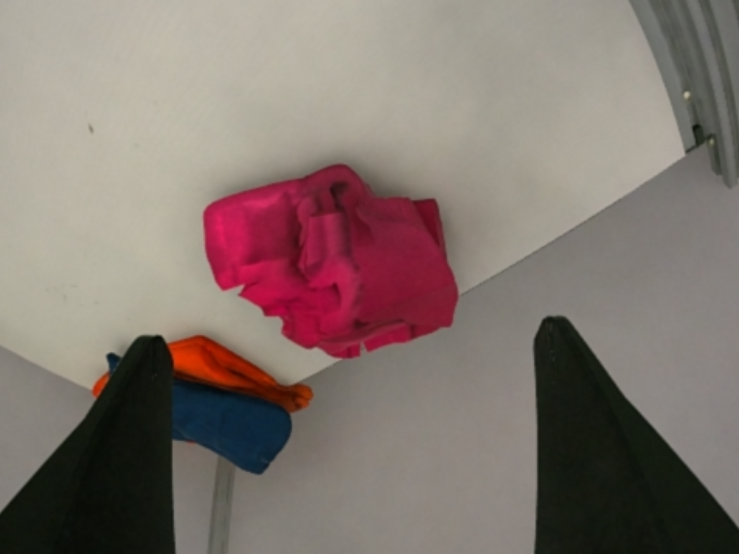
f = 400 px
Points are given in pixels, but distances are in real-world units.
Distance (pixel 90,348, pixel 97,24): 36.9 centimetres.
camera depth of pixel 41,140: 19.2 centimetres.
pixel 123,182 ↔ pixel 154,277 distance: 9.6 centimetres.
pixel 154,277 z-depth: 29.8 centimetres.
